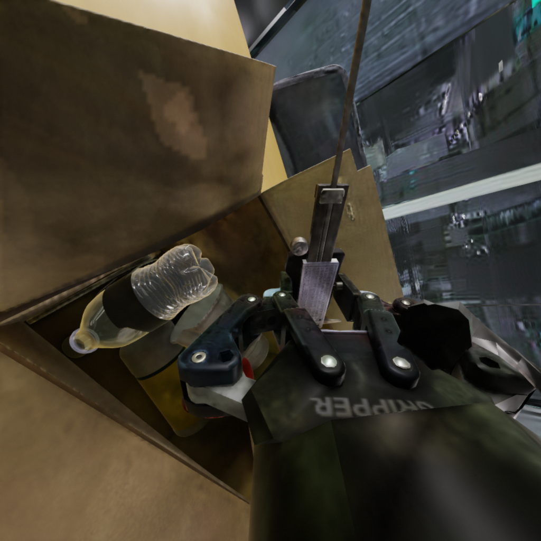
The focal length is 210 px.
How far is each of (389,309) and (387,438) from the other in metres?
0.10

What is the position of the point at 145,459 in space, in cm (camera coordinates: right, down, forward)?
(-5.4, 8.1, 8.9)

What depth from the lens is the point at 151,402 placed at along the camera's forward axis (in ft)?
0.93

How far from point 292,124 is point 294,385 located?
783 mm

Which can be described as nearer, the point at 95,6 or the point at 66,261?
the point at 66,261

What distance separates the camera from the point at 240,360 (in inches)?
3.11

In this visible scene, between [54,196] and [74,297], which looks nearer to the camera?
[54,196]

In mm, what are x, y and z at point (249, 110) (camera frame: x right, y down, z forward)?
(-12, -90, 117)

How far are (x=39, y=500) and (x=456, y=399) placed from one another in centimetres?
13.4

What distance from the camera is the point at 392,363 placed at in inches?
2.87

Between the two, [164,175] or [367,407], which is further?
[164,175]

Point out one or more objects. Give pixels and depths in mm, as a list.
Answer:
- grey metal caliper (322,271): 139 mm
- water bottle (166,286): 195 mm

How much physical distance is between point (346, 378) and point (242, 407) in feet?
0.12

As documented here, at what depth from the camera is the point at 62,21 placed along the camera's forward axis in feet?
0.16

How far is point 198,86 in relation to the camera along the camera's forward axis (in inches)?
3.35

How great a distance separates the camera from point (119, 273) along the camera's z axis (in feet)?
0.86

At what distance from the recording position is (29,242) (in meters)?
0.06

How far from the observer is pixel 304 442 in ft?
0.14
